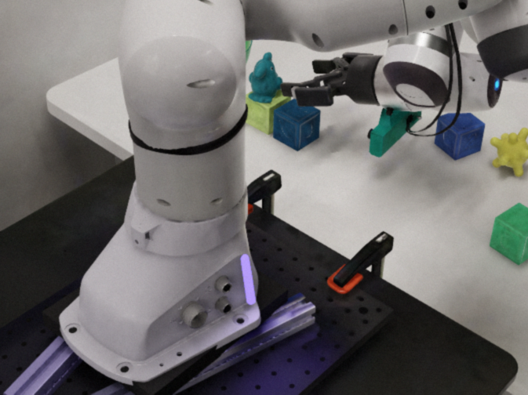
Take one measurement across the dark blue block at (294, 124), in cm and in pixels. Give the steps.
True span ≈ 7.6 cm
Edges: (273, 123), (320, 126)
Apparent span = sqrt((320 - 273)^2 + (126 - 123)^2) = 47 px
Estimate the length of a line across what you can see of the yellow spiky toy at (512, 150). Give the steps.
True span ≈ 7.0 cm
Edges: (508, 134), (520, 176)
Apparent span = sqrt((520 - 508)^2 + (176 - 134)^2) = 44 px
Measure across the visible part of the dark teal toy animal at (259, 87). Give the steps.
True span ≈ 6.5 cm
Edges: (250, 99), (275, 68)
Apparent span = sqrt((275 - 250)^2 + (99 - 68)^2) = 40 px
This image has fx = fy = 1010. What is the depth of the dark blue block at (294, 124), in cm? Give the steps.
Depth = focal length * true span / apparent span = 1010 * 7.6 / 47 = 163.3 cm
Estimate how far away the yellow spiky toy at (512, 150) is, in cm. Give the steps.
Depth = focal length * true span / apparent span = 1010 * 7.0 / 44 = 160.7 cm
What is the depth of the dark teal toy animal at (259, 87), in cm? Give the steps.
Depth = focal length * true span / apparent span = 1010 * 6.5 / 40 = 164.1 cm
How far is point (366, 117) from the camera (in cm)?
168.3
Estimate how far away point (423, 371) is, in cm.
110.0
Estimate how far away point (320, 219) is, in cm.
146.6
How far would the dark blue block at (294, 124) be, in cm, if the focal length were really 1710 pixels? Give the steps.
Depth = focal length * true span / apparent span = 1710 * 7.6 / 47 = 276.5 cm
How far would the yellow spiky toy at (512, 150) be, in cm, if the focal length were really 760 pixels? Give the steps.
Depth = focal length * true span / apparent span = 760 * 7.0 / 44 = 120.9 cm
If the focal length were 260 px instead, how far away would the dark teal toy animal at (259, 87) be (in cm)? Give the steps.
Depth = focal length * true span / apparent span = 260 * 6.5 / 40 = 42.2 cm
